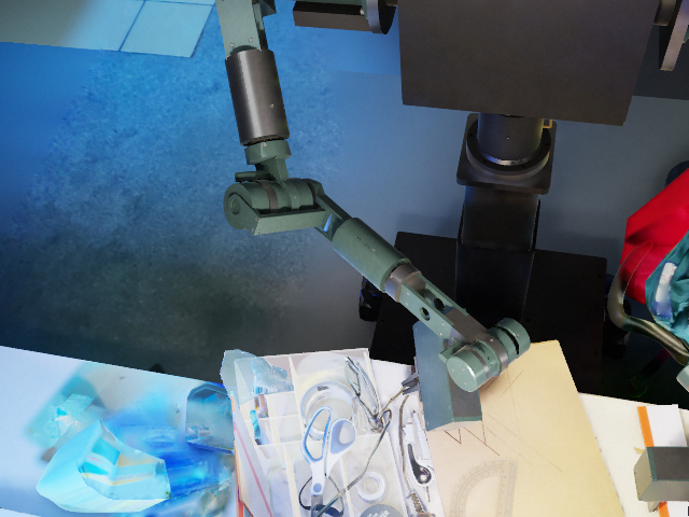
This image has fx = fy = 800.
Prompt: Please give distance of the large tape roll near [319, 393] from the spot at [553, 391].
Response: My estimate is 358 millimeters.

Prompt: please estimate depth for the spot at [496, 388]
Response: I'd estimate 1222 millimeters.

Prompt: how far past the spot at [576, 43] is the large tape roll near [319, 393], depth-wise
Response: 214 millimeters, approximately.

